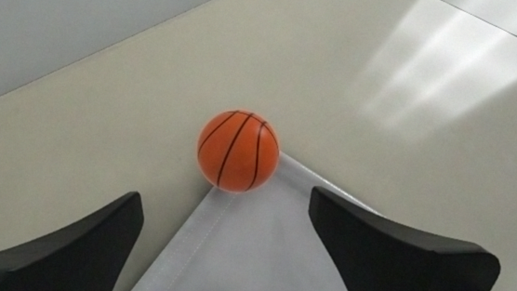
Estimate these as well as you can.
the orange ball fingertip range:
3 cm
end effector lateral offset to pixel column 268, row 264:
3 cm to the right
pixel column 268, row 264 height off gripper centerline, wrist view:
6 cm down
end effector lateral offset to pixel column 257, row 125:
2 cm to the right
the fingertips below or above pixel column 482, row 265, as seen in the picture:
above
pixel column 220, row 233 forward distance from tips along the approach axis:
3 cm
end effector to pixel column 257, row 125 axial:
2 cm
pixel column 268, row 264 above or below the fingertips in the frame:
below
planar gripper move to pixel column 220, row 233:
1 cm to the left / 5 cm down
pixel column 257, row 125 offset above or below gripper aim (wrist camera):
4 cm up
